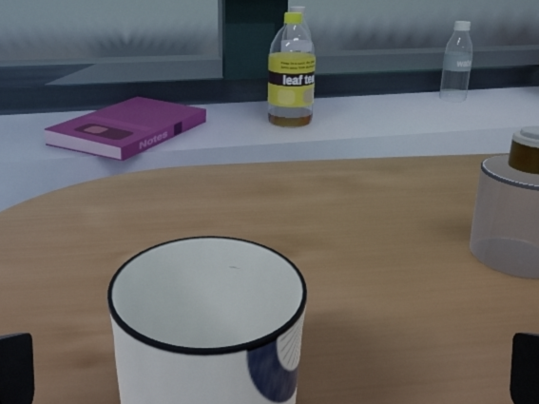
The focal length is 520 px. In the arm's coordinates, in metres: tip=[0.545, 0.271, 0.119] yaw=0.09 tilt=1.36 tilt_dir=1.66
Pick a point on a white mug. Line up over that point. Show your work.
White mug: at (225, 307)
Where the gripper would land: below the image
Error right in the image ≈ -0.014 m
Error up in the image ≈ 0.130 m
Image right, in the arm's axes = (cos(yaw), sin(yaw)) = (cos(0.09), sin(0.09)) = (0.996, 0.090)
Image up, in the arm's axes = (-sin(yaw), cos(yaw)) = (-0.090, 0.996)
Move = error right × image right + error up × image up = -0.014 × (0.996, 0.090) + 0.130 × (-0.090, 0.996) = (-0.026, 0.128) m
Target = tip + move = (0.545, 0.271) + (-0.026, 0.128) = (0.519, 0.399) m
Distance to move = √((-0.026)² + 0.128²) = 0.131 m
Already lined up (within 0.02 m)? 0.131 ≥ 0.02, so no
